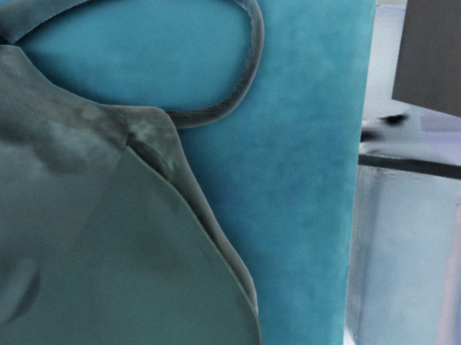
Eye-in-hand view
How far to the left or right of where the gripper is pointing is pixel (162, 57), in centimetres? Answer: left: 2.7
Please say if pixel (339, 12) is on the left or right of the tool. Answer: right
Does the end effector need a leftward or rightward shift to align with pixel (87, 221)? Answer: left
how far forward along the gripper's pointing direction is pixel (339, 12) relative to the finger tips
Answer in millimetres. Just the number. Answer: 300
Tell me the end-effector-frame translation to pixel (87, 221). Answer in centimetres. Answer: left: 6.8; down: 6.4; forward: 22.0
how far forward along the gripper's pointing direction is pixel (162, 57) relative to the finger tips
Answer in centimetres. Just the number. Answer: 30.0
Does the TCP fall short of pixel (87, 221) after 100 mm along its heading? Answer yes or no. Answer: Yes
